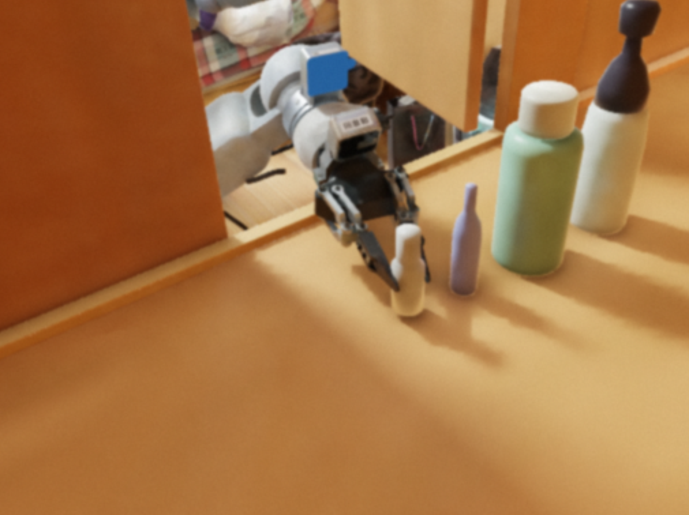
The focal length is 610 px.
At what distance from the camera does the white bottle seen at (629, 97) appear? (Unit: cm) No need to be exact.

52

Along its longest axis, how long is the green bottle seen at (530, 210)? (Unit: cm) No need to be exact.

17

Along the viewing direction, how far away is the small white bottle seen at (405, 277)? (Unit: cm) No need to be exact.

49

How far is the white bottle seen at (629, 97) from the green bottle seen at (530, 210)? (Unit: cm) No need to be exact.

13

